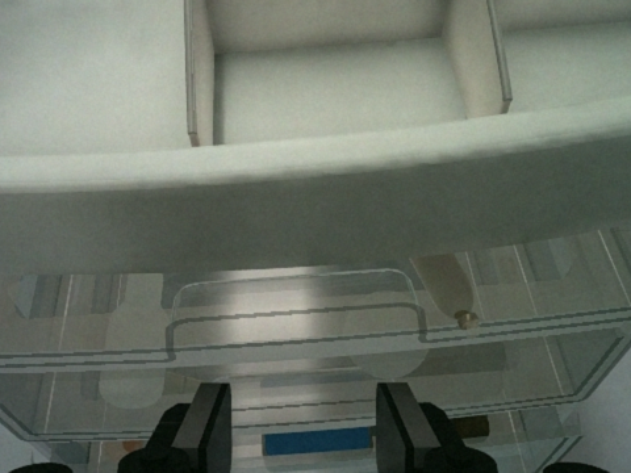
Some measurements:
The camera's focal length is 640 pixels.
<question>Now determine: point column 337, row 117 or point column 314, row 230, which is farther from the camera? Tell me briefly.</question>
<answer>That would be point column 337, row 117.</answer>
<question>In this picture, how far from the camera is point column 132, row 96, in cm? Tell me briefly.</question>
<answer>The depth is 16 cm.</answer>
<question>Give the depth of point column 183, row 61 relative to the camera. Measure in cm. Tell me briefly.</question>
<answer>Roughly 17 cm.</answer>
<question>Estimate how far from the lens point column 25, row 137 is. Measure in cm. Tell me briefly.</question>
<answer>The depth is 15 cm.</answer>
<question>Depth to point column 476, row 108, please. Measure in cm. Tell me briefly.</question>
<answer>Close to 14 cm.</answer>
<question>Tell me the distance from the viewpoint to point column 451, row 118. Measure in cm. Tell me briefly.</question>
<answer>That's 15 cm.</answer>
